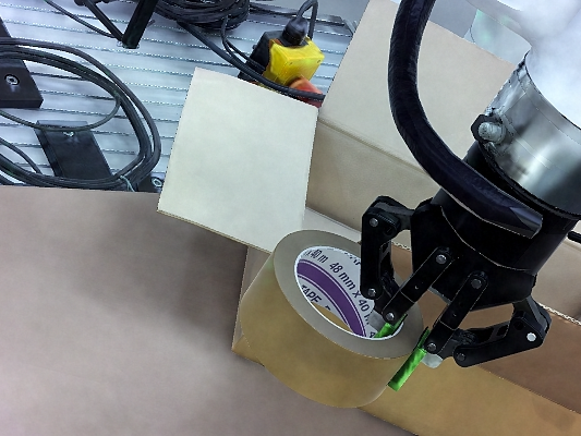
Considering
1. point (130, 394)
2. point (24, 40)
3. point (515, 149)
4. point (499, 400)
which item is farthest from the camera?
point (24, 40)

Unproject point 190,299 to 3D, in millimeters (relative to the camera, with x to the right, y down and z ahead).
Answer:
(-84, 68, 1175)

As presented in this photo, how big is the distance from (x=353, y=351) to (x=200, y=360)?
0.31m

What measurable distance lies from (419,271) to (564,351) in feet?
0.89

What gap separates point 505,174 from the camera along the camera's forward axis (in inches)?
30.67

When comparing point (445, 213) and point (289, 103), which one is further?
point (289, 103)

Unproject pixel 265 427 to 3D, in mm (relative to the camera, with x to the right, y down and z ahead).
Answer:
(-20, 166, 1104)

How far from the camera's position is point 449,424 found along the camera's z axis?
117.7cm

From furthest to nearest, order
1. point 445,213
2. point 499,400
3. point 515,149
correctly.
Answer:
point 499,400, point 445,213, point 515,149

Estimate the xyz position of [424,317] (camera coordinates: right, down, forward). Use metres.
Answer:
(0.103, 0.077, 1.076)

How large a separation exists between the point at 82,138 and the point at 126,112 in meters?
0.07

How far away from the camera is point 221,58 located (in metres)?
1.78

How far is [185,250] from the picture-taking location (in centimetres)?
122.1

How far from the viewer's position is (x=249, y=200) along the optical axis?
1129 mm

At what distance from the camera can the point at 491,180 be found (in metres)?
0.78

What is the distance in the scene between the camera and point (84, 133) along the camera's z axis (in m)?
1.50

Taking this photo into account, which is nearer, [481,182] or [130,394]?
[481,182]

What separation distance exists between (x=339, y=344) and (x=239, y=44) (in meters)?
1.04

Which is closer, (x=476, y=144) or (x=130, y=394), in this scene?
(x=476, y=144)

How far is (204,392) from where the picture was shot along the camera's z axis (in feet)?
3.60

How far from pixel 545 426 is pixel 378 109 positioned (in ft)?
1.11

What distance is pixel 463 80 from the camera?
132.8cm

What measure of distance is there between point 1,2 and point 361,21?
51.6cm
